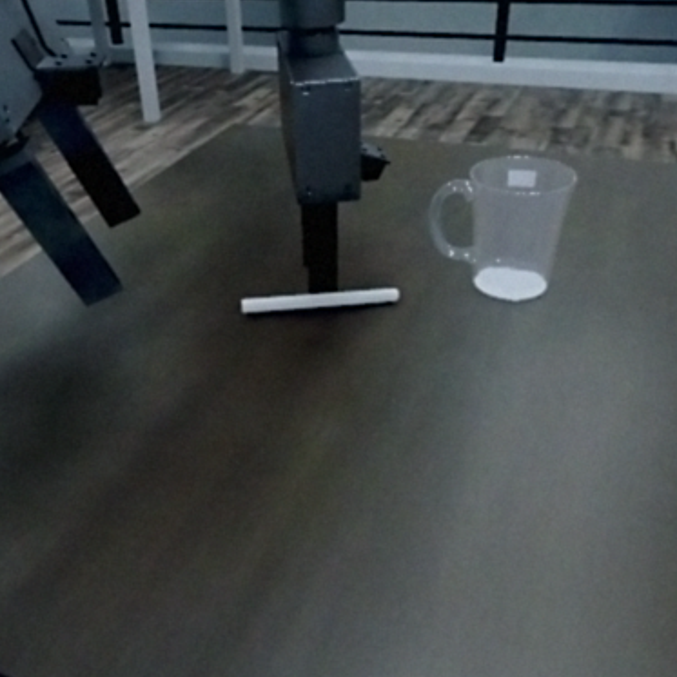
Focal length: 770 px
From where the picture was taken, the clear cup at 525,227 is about 24.7 in away.
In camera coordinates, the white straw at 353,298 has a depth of 26.1 in.
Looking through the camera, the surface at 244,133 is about 42.0 in away.
